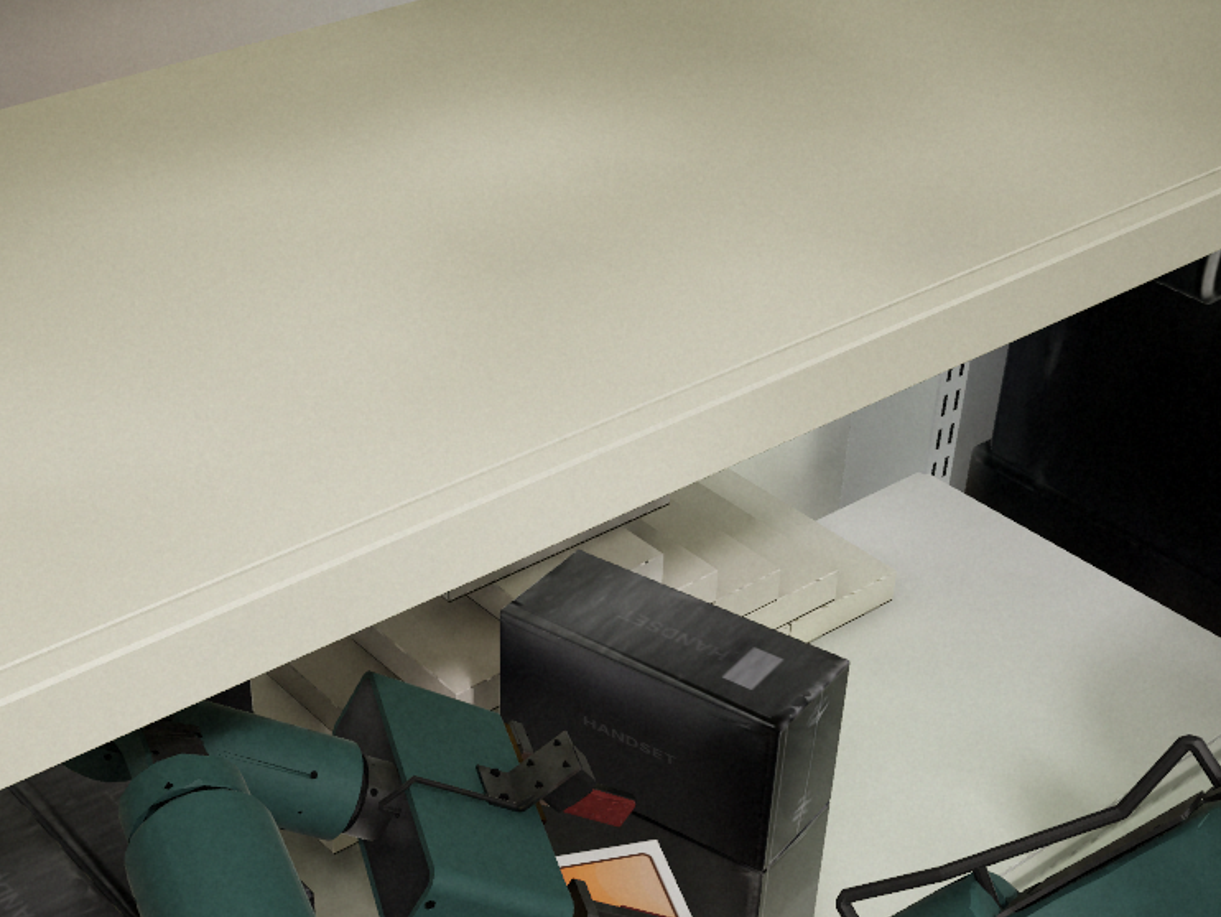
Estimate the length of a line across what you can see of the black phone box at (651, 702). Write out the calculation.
Real span: about 19.7 cm
Endpoints: (500, 640), (834, 777)
Span in pixels = sqrt((834 - 500)^2 + (777 - 640)^2) = 361 px
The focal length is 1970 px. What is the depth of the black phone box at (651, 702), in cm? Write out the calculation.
Distance from the camera = focal length * real span / span in pixels = 1970 * 19.7 / 361 = 107.5 cm
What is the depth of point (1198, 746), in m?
0.546
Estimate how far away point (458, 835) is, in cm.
86.6
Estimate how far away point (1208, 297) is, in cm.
145.0
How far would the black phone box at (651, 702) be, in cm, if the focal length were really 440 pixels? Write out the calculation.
Distance from the camera = focal length * real span / span in pixels = 440 * 19.7 / 361 = 24.0 cm
